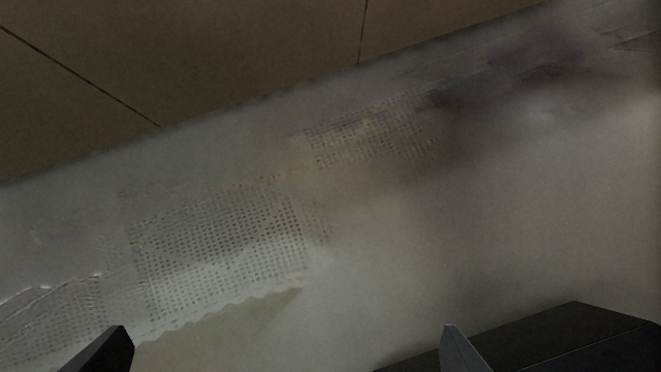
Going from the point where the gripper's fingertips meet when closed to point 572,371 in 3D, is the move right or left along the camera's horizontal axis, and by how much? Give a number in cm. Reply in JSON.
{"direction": "right", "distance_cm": 42.2}

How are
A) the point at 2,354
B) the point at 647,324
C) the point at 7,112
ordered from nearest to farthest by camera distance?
the point at 7,112 < the point at 647,324 < the point at 2,354

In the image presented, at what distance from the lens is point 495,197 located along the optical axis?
0.904 meters

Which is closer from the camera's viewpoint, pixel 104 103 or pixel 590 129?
pixel 104 103

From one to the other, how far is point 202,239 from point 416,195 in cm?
53.0

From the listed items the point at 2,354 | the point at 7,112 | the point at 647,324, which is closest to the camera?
the point at 7,112

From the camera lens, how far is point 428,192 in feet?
2.974

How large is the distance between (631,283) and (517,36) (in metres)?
0.663

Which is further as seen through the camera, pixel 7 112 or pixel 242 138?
pixel 242 138

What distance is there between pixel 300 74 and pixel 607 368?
762 millimetres

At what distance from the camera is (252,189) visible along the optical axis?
2.985 feet

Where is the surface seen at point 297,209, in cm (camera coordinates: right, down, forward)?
(-7.9, 5.7, 90.3)

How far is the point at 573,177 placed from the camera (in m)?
0.910

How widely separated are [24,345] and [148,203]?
42.9cm

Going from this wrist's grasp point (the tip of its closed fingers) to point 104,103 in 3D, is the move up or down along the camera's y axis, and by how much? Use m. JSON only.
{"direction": "up", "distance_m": 0.183}

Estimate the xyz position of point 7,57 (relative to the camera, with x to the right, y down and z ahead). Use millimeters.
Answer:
(-387, -154, 443)

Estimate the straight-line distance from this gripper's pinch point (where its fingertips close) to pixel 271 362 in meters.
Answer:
0.832

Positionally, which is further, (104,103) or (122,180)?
(122,180)

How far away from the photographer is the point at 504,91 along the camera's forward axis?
939 millimetres

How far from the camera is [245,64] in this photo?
64.2 centimetres

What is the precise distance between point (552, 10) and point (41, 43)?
110.1 cm

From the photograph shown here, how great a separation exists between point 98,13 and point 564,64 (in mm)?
1018

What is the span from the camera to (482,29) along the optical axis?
961 millimetres

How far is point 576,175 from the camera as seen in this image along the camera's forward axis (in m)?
0.910

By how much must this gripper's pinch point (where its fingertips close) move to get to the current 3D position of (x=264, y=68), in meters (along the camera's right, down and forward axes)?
(-0.106, -0.263, 0.562)

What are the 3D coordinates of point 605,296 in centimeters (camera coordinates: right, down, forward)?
(64.9, 25.9, 87.2)

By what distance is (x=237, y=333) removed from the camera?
866 millimetres
